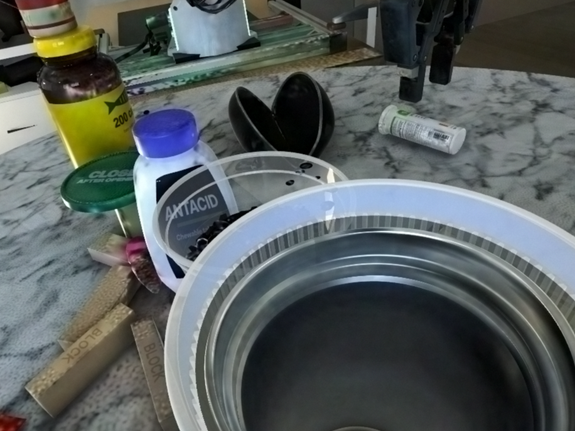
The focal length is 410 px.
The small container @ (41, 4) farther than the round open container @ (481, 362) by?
Approx. 20.7 centimeters
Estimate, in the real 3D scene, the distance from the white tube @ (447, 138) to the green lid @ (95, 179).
Approx. 34.3 centimeters
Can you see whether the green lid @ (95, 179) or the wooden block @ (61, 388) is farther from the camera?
The green lid
